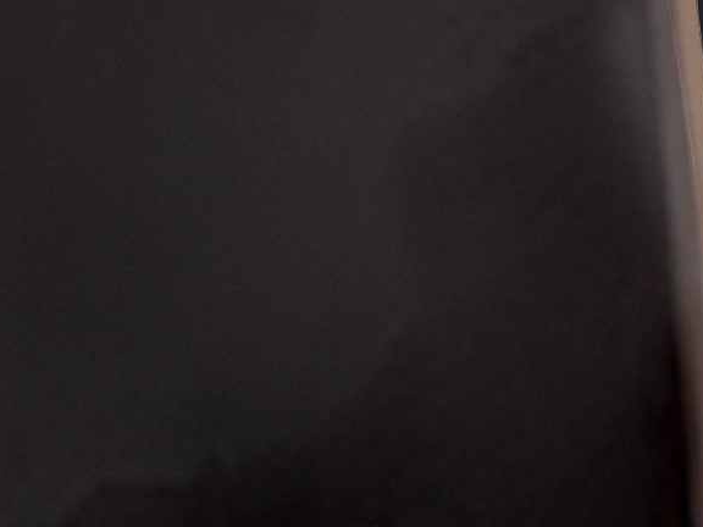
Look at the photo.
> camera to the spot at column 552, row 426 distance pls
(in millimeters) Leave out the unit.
89
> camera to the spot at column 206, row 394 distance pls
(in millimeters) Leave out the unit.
89
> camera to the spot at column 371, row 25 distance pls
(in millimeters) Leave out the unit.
96
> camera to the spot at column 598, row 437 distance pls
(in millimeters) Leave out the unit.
89
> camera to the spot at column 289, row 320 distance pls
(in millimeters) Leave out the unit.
90
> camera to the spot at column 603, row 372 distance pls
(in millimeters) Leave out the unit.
91
